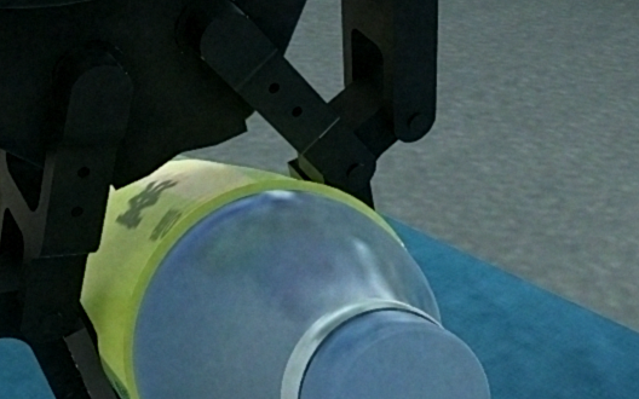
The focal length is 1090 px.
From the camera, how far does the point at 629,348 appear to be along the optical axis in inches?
21.33

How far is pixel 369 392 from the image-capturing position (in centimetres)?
16.1

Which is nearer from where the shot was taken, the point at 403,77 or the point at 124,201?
the point at 403,77

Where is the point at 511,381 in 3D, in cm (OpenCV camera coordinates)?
(9.0, 8.6, 51.1)

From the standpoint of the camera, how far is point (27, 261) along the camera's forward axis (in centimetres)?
22.8

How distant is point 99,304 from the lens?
24.4 cm

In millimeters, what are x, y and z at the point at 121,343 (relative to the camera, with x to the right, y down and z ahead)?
(-38, 28, 217)

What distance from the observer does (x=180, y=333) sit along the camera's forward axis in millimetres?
197

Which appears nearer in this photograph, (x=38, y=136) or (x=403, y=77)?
(x=38, y=136)

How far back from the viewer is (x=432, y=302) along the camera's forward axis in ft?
0.68

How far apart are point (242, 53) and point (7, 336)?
0.08m

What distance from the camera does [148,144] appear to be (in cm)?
22.6

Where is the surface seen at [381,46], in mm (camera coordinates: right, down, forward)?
(14, -35, 248)

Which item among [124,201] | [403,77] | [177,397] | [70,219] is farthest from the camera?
[124,201]

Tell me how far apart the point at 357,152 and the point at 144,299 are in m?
0.07

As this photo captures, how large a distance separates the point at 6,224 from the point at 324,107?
0.07 meters

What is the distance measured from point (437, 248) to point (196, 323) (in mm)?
438

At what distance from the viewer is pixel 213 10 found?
0.21 metres

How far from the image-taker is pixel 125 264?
23.2 cm

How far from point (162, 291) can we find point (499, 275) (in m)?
0.42

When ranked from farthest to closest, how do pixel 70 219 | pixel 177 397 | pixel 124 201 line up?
1. pixel 124 201
2. pixel 70 219
3. pixel 177 397

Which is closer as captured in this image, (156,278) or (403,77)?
(156,278)

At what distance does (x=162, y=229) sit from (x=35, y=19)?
0.163 ft
